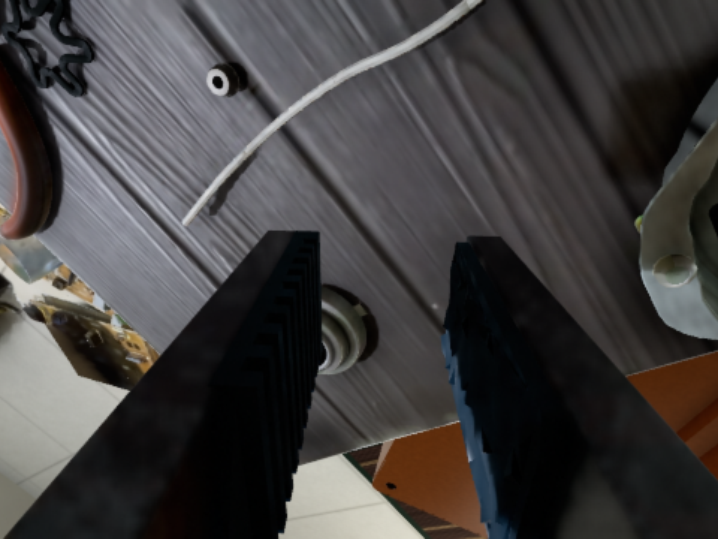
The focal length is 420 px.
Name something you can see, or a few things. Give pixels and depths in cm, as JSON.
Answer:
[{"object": "thin white wire", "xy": [347, 75], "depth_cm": 11.1}, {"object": "nut", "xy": [217, 90], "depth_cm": 12.2}, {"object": "red handled cutting pliers", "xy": [26, 213], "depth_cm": 16.9}, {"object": "black star shaped ring", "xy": [35, 12], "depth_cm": 12.7}, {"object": "scorched circuit board", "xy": [86, 343], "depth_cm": 94.0}]

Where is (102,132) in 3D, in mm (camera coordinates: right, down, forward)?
(-89, -48, 148)

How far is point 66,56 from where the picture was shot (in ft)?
0.433

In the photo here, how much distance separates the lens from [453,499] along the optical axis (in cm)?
45.8

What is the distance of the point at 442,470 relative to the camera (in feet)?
1.439

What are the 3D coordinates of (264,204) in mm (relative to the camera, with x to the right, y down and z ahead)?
(-32, -22, 144)

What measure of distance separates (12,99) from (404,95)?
134 millimetres

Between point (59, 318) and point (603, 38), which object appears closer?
point (603, 38)

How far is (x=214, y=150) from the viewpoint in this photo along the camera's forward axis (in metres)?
0.138

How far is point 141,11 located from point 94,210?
0.081m

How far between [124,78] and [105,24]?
15mm

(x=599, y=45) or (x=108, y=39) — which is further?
(x=108, y=39)

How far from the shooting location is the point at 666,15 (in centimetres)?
8.9

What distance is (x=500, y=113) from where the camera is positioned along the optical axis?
10.8 cm

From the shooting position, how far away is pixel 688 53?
0.091 meters

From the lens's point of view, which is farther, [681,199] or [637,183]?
[637,183]

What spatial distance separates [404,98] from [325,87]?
22mm

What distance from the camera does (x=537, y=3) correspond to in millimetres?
94
